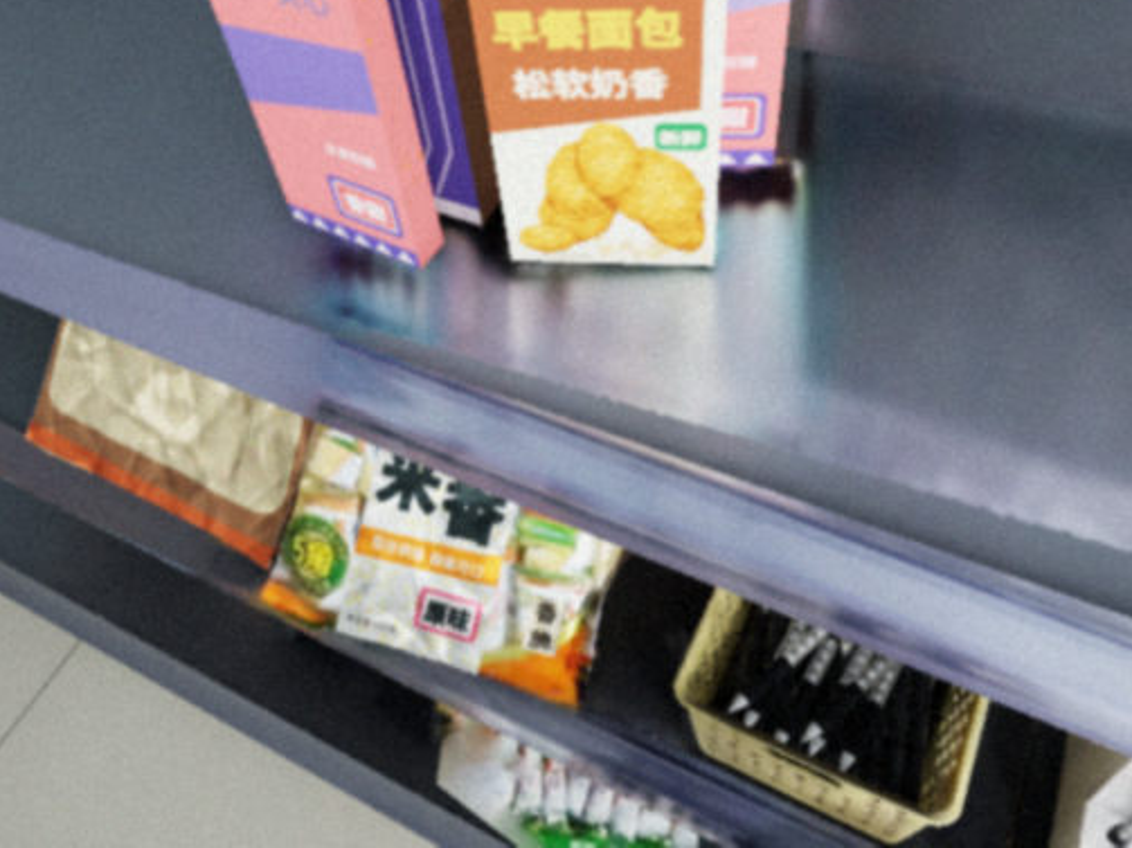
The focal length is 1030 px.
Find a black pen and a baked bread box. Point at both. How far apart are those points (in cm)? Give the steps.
Black pen: pixel (917, 716), depth ≈ 67.6 cm
Baked bread box: pixel (593, 147), depth ≈ 47.3 cm
Difference across the image ≈ 41.4 cm
Depth difference = 67.6 - 47.3 = 20.3 cm
Straight-line distance = √(difference across the image² + depth difference²) = √(41.4² + 20.3²) = 46.1 cm
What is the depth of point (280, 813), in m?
1.168
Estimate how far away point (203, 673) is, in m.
1.097
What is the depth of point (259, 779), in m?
1.195
